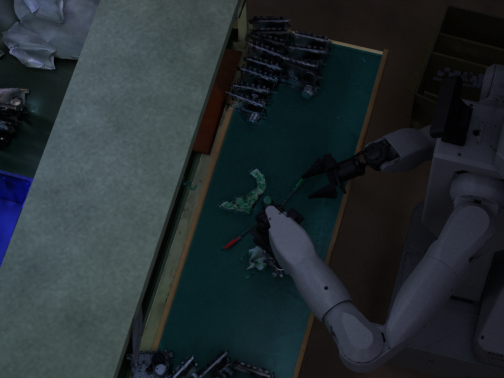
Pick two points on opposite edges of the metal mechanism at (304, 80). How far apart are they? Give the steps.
Actual span ≈ 11.2 cm
Edges: (284, 74), (320, 86)
Apparent span = sqrt((320 - 284)^2 + (86 - 74)^2) = 38 px
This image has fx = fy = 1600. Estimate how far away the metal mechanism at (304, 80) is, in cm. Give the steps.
Distance = focal length * actual span / apparent span = 1600 * 11.2 / 38 = 471.6 cm
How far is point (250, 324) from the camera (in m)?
4.378
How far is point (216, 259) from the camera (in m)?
4.465
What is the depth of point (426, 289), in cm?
399.5
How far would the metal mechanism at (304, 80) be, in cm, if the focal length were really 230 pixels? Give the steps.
Distance = focal length * actual span / apparent span = 230 * 11.2 / 38 = 67.8 cm
